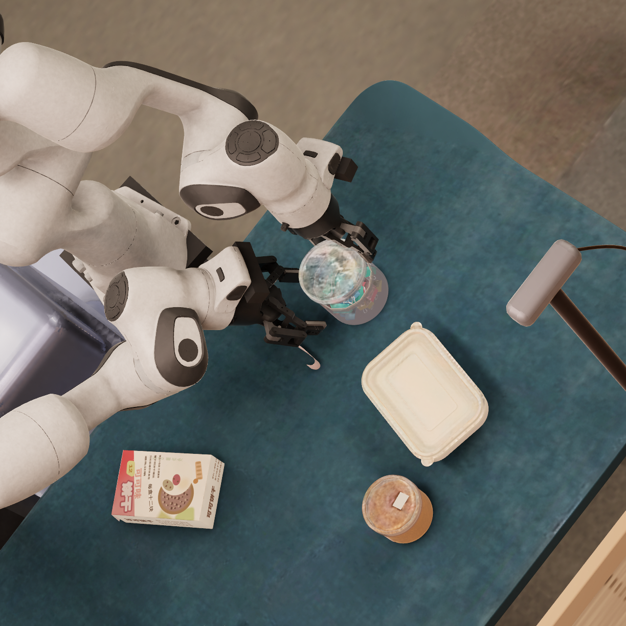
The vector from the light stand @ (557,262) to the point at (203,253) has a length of 4 ft.
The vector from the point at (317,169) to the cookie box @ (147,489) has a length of 2 ft.
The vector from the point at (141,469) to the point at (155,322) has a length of 1 ft.
